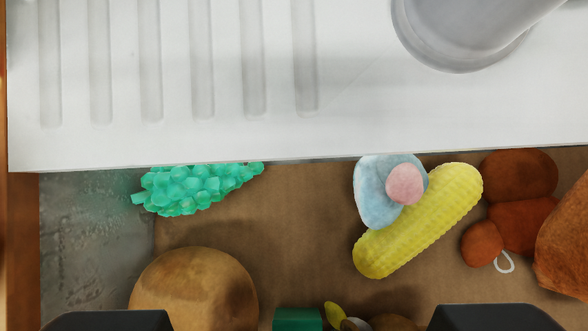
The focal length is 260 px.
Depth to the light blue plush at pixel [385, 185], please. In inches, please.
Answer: 5
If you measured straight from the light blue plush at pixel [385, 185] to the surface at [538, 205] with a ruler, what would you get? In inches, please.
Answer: 4
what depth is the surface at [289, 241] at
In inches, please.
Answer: 7
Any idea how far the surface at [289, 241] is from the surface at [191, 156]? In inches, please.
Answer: 5
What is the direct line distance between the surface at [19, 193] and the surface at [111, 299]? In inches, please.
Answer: 3
